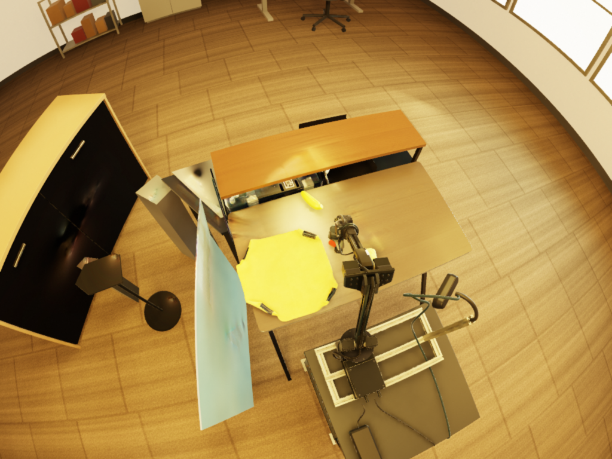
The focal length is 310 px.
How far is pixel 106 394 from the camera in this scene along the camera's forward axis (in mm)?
1363

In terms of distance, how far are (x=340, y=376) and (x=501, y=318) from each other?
141.2cm

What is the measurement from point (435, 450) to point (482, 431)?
0.32 meters

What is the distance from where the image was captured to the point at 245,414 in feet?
4.56

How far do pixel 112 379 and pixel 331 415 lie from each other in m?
1.41

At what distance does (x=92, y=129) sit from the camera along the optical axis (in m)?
1.35

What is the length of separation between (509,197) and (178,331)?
2.57 meters

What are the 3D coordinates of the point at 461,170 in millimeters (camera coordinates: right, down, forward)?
(1238, -473, 2188)

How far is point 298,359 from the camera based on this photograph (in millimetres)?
1543

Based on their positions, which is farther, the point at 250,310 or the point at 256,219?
the point at 250,310

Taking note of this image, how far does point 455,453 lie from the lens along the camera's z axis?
1269 mm

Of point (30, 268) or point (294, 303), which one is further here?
point (30, 268)

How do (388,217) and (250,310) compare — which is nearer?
(388,217)

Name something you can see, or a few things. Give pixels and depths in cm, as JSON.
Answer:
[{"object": "power supply brick", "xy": [364, 449], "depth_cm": 72.8}, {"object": "yellow cloth", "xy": [295, 275], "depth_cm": 99.1}]

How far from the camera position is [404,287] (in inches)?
68.69

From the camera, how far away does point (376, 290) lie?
2.028 ft

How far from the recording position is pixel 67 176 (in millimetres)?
1242

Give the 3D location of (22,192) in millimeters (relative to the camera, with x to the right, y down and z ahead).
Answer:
(-1379, -182, 1027)
